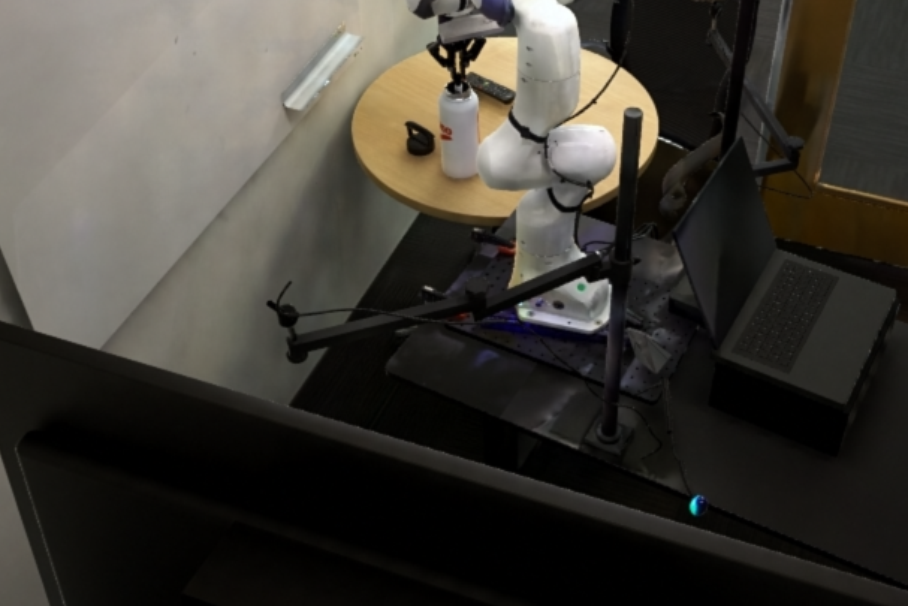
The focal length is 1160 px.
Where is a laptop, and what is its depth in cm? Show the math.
Pixel: (796, 328)
Opposite edges: (687, 209), (857, 379)
Apparent span = √((857 - 687)² + (379 - 209)²) = 240 px
Real span ≈ 42.6 cm
Distance = focal length × real span / apparent span = 1160 × 42.6 / 240 = 205.9 cm
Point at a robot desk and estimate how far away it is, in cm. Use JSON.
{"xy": [865, 493], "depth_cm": 202.1}
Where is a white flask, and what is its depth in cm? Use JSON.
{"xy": [461, 142], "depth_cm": 265.1}
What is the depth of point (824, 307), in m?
2.171
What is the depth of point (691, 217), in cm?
200.7
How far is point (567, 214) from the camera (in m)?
2.143
